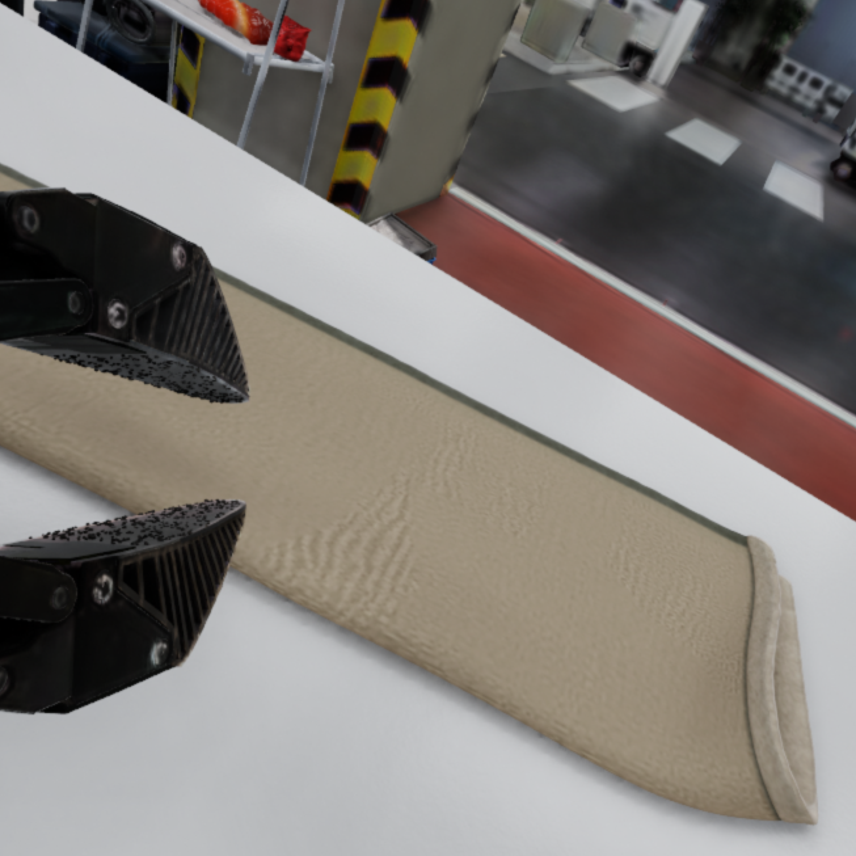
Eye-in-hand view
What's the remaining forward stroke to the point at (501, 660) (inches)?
3.4 inches

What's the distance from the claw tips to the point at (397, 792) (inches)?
4.7 inches

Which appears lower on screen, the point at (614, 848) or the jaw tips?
The point at (614, 848)

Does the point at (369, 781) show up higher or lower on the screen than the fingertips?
Lower

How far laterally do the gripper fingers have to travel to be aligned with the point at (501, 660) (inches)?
2.6 inches right

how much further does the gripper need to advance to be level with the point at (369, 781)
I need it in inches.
1.4 inches

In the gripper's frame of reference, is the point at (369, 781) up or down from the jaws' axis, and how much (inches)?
4.0 inches down

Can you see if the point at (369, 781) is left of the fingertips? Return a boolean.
False

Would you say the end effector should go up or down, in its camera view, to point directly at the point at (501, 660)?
Down

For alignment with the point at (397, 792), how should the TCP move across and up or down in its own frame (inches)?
1.5 inches right, 4.1 inches down

